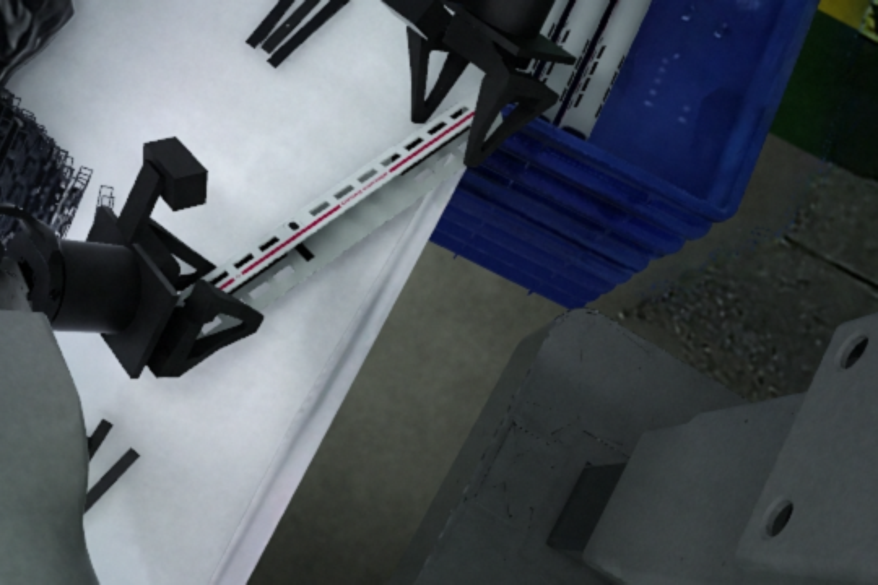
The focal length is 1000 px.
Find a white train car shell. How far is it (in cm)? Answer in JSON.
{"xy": [327, 241], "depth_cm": 75.1}
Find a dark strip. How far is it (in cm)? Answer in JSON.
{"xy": [90, 496], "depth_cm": 69.9}
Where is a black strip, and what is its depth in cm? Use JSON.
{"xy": [278, 13], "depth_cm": 78.9}
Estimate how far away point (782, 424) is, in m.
0.813
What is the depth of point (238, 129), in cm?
76.9
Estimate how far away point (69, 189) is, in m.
0.737
